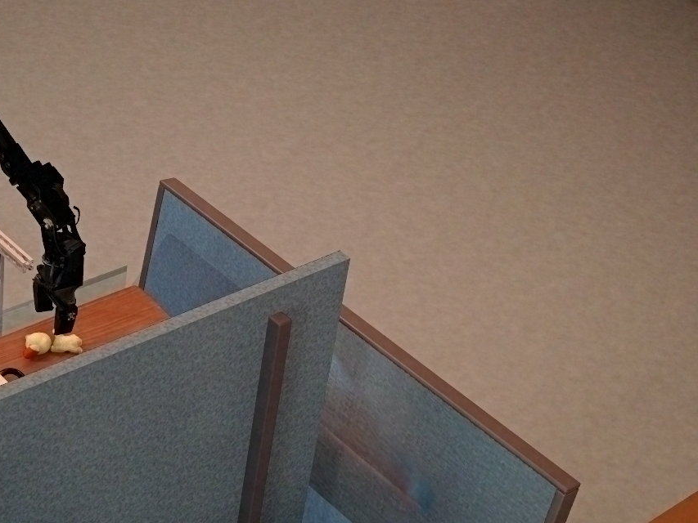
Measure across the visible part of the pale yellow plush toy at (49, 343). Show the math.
Actual span ≈ 7.8 cm
Opposite edges: (26, 346), (81, 340)
Apparent span = √((81 − 26)² + (346 − 340)²) = 55 px
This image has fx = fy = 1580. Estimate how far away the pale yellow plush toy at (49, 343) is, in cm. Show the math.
Depth = focal length × actual span ÷ apparent span = 1580 × 7.8 ÷ 55 = 224.1 cm
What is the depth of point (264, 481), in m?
2.084
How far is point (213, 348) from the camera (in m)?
1.894
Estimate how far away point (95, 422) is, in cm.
181.3
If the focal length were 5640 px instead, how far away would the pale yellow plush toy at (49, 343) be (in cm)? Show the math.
Depth = focal length × actual span ÷ apparent span = 5640 × 7.8 ÷ 55 = 799.9 cm
